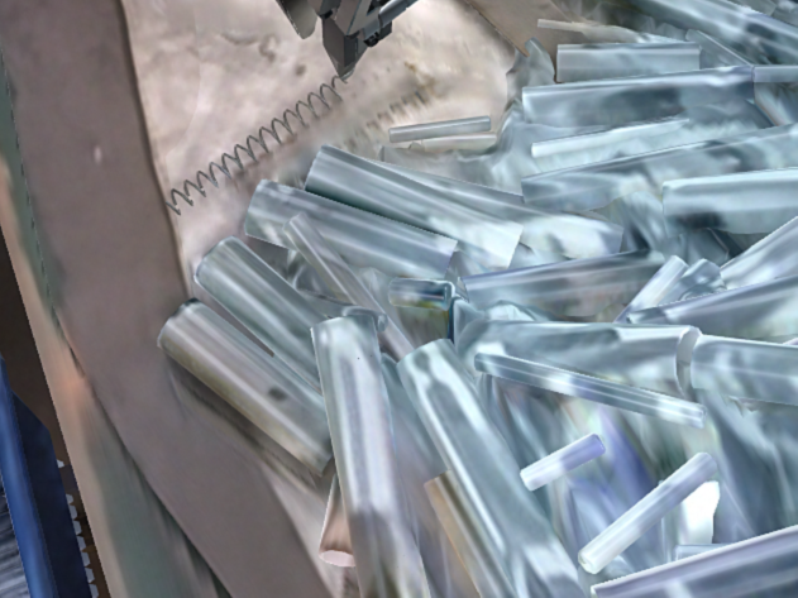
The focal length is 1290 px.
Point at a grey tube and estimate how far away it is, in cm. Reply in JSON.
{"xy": [301, 408], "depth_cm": 41.4}
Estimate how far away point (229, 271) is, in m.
0.432
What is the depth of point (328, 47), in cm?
41.5
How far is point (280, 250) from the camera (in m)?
0.454
